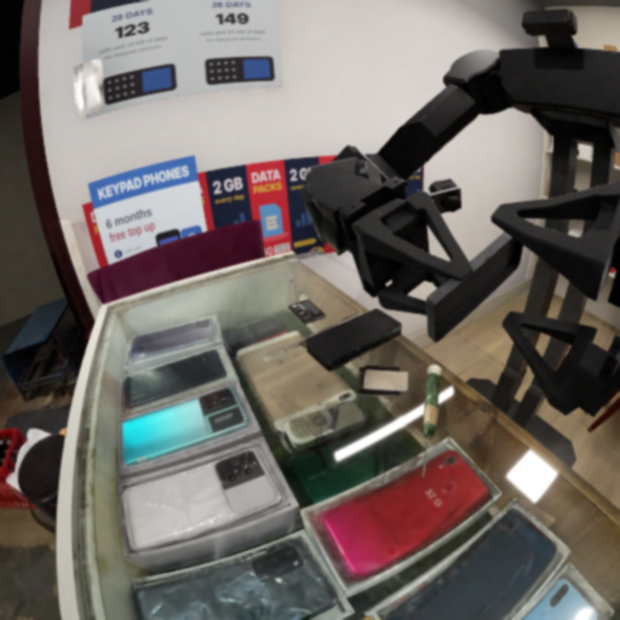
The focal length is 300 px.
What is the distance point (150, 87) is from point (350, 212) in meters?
0.898

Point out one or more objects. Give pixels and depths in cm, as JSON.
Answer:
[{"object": "small grey plate", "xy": [371, 384], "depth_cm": 29.1}, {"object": "green screwdriver", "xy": [434, 394], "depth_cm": 25.7}, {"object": "black phone battery", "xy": [310, 310], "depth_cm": 42.1}]

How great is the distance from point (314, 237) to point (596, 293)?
1.105 metres

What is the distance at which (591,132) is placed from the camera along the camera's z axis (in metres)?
0.327

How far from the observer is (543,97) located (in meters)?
0.314

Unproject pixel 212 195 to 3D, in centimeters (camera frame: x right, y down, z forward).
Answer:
(-31.8, -37.4, 90.5)

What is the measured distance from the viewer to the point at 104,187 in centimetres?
72.6

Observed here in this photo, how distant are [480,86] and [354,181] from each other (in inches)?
17.44

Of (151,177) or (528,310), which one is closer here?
(528,310)

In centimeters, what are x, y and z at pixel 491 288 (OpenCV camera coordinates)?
(14.9, -1.7, 21.9)

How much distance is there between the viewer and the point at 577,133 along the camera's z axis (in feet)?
1.174

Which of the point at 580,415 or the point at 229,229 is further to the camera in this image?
the point at 580,415

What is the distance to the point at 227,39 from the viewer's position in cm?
66.8

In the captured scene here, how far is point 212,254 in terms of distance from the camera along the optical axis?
0.636 m

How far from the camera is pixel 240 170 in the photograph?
0.908 meters

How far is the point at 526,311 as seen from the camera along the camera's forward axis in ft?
2.025

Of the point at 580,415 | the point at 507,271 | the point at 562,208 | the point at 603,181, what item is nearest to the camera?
the point at 562,208

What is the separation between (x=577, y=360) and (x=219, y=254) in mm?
646
